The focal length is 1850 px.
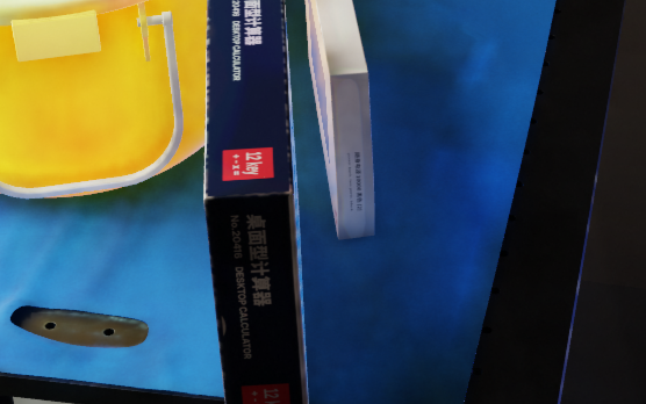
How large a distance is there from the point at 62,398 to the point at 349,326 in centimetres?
14.1

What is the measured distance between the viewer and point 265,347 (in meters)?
0.80

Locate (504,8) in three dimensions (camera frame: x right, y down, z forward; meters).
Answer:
(0.110, -0.117, 1.122)

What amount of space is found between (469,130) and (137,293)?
21.7cm

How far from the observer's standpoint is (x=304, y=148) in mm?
1013

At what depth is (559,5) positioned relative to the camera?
3.692ft

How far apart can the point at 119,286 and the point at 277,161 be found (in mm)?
185

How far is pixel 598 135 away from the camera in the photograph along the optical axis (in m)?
1.01

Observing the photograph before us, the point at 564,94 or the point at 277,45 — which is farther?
the point at 564,94

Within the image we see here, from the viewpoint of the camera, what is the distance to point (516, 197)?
970 millimetres

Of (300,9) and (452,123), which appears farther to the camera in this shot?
(300,9)

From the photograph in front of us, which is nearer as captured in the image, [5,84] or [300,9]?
[5,84]

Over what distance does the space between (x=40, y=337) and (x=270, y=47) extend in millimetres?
182

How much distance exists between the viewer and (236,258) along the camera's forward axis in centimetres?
76.9

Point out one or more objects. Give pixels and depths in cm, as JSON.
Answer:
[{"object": "calculator box", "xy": [259, 146], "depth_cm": 77.8}]

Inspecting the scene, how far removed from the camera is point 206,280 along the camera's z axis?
92.4 centimetres

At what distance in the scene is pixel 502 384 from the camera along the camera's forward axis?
2.803 ft

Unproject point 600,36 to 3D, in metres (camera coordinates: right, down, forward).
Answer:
(0.164, -0.098, 1.094)
